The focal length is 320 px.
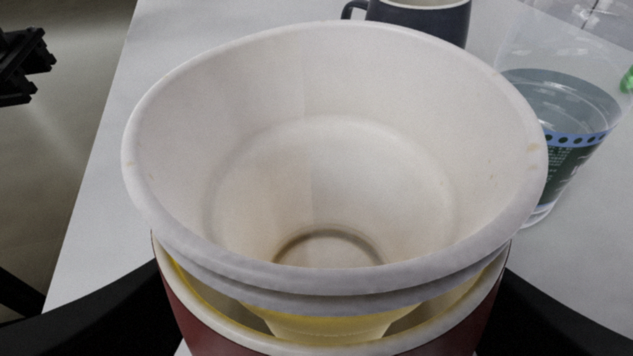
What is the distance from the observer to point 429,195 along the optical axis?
0.085 metres

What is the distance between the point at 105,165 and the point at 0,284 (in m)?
0.468

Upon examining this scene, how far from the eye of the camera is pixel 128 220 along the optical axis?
216 mm

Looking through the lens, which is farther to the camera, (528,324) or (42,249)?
(42,249)

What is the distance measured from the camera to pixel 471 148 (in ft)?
0.232

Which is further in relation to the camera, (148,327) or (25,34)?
(25,34)

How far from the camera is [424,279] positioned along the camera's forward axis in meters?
0.036

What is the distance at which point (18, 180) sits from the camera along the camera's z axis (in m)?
1.323

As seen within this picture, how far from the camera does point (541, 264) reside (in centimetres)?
18.5

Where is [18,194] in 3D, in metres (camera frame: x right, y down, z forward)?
(-1.188, 0.065, 1.267)

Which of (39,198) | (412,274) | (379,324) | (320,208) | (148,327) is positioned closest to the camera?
(412,274)

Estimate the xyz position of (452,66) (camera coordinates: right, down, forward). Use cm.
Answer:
(3.1, -2.6, 7.3)

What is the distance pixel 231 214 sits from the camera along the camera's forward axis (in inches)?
3.44

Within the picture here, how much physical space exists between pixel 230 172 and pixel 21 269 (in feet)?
4.477

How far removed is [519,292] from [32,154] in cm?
190.1

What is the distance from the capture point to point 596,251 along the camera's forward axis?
0.189 meters
